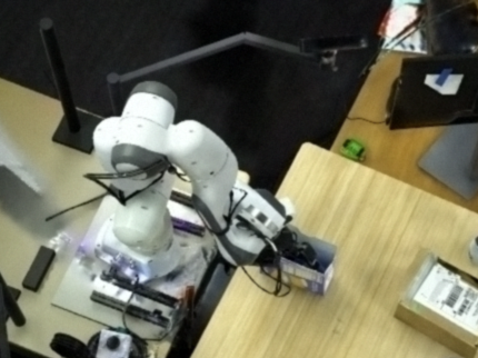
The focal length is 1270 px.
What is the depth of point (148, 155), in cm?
265.4
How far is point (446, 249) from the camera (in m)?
3.349
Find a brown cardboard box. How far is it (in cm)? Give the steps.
Position in the image: (434, 291)
Edges: (427, 336), (464, 272)
Span in the image = sqrt((464 - 427)**2 + (336 - 272)**2) = 74 px
Physical span ~ 19.0 cm
Distance from the camera = focal length * physical span / span in the image = 1270 * 19.0 / 74 = 326.1 cm
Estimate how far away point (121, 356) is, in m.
3.177
